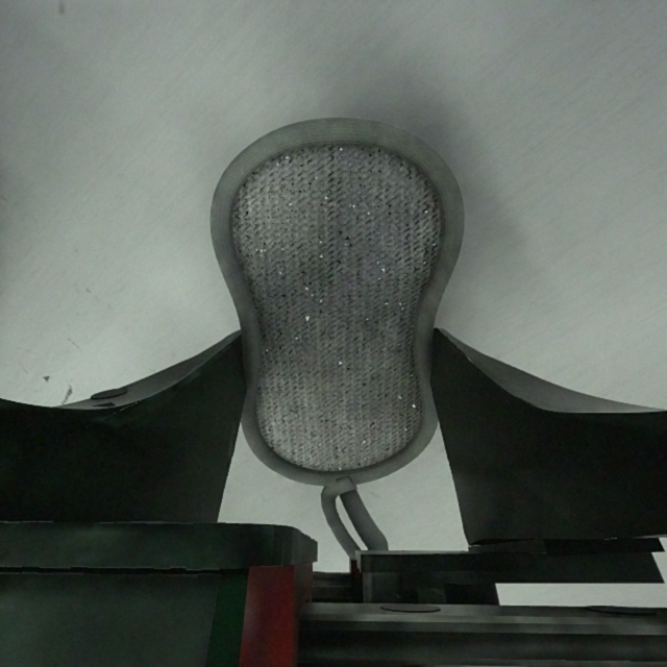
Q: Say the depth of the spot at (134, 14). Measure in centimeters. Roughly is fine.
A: ~15 centimetres
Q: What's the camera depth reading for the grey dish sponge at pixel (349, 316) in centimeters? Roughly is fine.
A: ~13 centimetres
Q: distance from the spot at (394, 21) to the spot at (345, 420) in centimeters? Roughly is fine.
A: ~18 centimetres
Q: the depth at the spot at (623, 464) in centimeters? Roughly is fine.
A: ~5 centimetres
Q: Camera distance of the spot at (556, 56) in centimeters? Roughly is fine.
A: ~15 centimetres
